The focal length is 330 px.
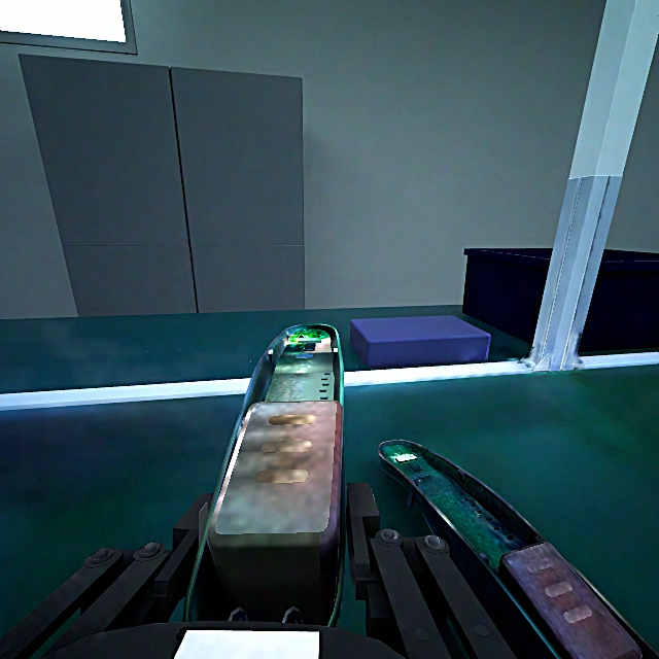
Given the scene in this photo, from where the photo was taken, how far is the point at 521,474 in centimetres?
28.6

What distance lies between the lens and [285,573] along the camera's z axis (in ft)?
0.256

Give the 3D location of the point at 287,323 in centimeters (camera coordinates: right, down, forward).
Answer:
(-8.8, -1.2, 69.1)

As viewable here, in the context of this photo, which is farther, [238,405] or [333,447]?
[238,405]

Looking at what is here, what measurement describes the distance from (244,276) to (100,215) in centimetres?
41.7

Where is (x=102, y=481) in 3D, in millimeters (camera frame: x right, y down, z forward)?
(-188, 126, 273)

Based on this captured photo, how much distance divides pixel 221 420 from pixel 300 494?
0.301m

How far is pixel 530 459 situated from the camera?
0.996 ft

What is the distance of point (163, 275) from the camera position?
990 mm

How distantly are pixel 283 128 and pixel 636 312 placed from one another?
36.16 inches

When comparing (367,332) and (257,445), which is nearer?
(257,445)

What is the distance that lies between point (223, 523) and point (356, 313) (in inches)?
27.92

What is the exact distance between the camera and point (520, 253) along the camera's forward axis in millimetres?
778

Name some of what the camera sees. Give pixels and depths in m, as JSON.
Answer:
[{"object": "purple case", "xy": [456, 340], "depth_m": 0.493}]

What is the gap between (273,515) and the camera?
79 millimetres

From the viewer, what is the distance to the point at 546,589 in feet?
0.454

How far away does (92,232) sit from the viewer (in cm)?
92.5
